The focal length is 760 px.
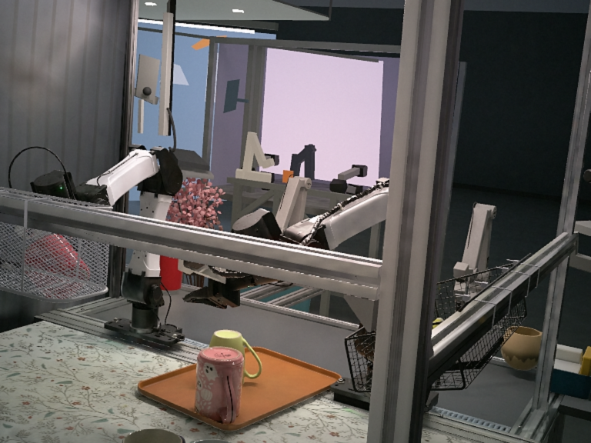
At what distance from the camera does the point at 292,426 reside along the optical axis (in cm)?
142.5

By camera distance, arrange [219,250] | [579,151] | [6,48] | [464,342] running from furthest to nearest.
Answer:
[6,48] → [579,151] → [464,342] → [219,250]

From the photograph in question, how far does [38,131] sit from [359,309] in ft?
4.52

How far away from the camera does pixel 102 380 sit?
156.5 cm

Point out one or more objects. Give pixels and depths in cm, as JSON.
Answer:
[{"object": "white mesh basket", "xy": [59, 301], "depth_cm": 89.4}, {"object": "black wire basket", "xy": [505, 269], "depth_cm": 111.4}, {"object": "pink mug", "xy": [225, 404], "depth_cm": 140.3}]

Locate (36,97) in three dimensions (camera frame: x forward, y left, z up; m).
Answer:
(1.807, 0.617, 0.296)

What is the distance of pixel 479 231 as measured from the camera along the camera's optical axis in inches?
82.76

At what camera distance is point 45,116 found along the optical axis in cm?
184.0

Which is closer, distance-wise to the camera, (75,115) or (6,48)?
(6,48)

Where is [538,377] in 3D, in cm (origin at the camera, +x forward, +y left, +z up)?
(161.1, -51.6, -33.1)

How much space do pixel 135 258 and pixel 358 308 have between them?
1183mm

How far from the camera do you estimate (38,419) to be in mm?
1362

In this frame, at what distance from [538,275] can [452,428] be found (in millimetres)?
454

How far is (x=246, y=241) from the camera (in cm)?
72.4

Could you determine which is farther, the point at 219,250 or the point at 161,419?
the point at 161,419

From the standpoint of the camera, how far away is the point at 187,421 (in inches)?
55.36

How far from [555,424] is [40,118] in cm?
146.6

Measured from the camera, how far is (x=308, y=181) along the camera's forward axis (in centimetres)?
246.3
